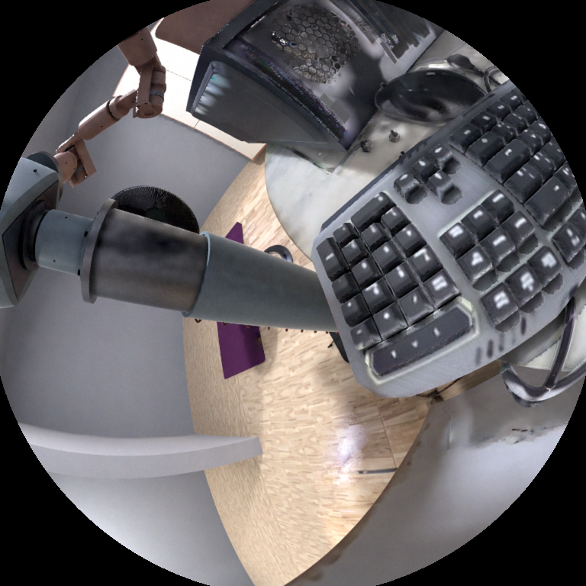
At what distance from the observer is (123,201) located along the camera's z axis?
0.695 meters

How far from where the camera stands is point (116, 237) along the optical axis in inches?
8.76

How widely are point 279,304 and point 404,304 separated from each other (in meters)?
0.345

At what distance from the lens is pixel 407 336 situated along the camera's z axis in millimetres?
111

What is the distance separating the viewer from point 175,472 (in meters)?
0.761

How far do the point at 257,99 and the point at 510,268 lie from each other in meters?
0.256

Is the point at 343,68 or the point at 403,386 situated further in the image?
the point at 343,68

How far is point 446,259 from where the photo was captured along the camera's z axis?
4.04 inches

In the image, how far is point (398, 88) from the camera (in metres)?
0.119

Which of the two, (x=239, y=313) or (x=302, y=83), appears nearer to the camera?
(x=302, y=83)

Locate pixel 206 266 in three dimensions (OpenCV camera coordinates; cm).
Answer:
(-14.4, -4.4, 32.7)

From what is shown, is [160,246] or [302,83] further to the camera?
[160,246]

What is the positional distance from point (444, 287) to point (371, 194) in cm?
10.1

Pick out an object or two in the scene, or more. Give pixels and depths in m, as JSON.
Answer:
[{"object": "cable", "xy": [508, 376], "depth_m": 0.068}, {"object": "black mouse", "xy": [419, 94], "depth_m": 0.109}]

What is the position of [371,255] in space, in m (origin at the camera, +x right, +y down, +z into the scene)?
(0.057, -0.027, 0.145)

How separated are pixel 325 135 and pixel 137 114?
44.8cm

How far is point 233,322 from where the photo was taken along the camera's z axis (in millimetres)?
425

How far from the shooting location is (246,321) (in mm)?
432
